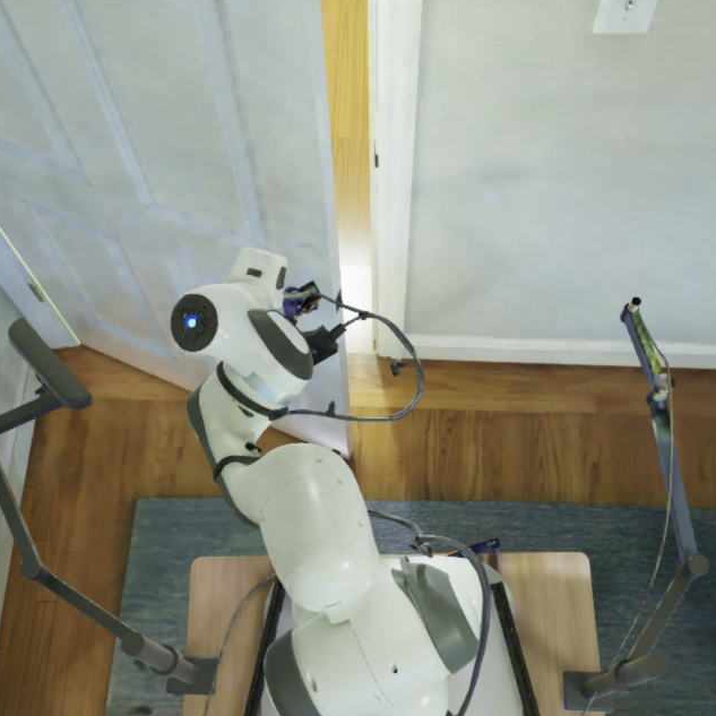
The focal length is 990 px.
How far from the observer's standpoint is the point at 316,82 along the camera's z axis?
1147 mm

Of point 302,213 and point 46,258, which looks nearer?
point 302,213

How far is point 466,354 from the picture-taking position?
8.565ft

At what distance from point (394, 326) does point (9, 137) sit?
784mm

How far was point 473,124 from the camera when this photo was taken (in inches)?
67.29

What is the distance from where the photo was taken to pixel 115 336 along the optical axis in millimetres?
2463

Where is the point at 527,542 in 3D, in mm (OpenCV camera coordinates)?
(421, 458, 2452)

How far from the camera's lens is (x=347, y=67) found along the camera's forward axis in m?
3.04

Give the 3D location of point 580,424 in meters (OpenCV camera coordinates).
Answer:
(0.581, 0.174, 2.574)

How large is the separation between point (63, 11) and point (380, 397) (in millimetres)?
1537

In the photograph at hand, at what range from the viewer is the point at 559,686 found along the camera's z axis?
160.7cm

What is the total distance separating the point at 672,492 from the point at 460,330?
3.712 ft

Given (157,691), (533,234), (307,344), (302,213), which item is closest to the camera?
(307,344)

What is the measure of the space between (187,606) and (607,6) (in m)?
1.68

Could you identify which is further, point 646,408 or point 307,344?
point 646,408

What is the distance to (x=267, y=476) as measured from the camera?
101.7 cm

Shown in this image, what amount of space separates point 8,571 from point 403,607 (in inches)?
70.59

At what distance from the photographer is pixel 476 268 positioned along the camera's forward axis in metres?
2.19

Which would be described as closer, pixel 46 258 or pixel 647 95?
pixel 647 95

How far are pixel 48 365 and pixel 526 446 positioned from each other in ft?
4.78

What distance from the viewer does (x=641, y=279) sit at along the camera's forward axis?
221.0 centimetres

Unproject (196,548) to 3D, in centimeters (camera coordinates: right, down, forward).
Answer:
(-40.4, 47.4, 246.3)

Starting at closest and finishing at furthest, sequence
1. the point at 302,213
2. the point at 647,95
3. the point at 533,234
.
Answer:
the point at 302,213
the point at 647,95
the point at 533,234
